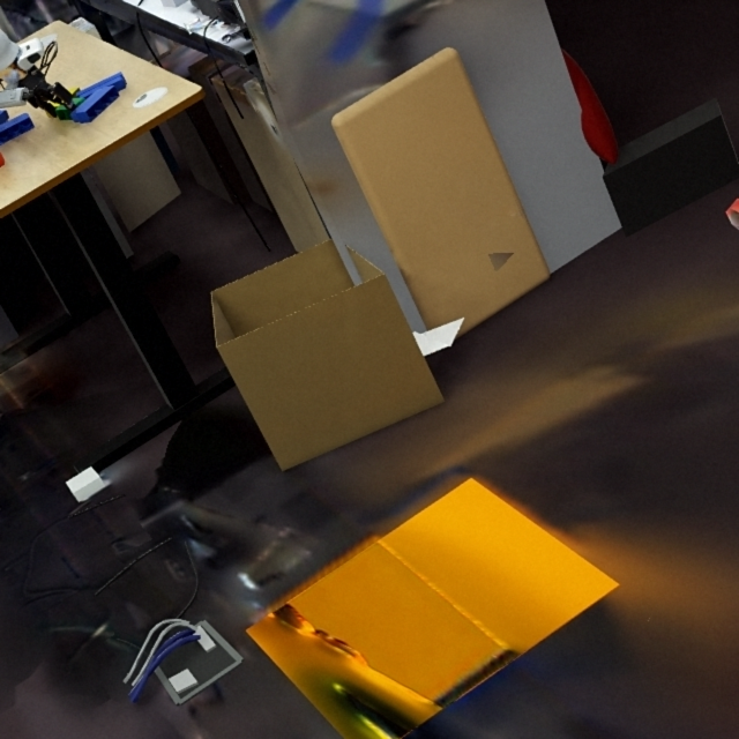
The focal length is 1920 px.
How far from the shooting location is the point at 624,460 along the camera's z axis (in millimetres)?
4011

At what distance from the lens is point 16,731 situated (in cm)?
408.8

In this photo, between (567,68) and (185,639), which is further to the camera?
(567,68)

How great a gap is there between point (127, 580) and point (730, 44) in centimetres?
240.5

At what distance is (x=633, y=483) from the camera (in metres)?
3.929

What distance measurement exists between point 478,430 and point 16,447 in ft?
4.920

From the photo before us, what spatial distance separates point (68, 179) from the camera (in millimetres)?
4653

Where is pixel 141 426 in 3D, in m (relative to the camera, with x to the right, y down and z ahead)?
(-0.590, 0.148, 4.961)

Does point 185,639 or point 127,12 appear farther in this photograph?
point 127,12

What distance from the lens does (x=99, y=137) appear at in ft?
15.081

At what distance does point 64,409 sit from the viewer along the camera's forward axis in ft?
17.404

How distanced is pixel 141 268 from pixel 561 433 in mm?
2032

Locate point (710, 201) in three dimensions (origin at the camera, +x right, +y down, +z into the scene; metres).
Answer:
(0.852, -0.419, 4.791)

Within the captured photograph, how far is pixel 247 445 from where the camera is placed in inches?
185.68

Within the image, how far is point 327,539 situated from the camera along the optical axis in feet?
13.838

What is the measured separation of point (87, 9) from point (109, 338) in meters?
1.244

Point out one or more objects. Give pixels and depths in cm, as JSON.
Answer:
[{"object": "white adapter", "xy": [91, 479], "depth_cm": 482.9}, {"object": "long blue building block", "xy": [94, 109], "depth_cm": 473.2}, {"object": "open carton", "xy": [292, 361], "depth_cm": 441.2}]

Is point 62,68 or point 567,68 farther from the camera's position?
point 62,68
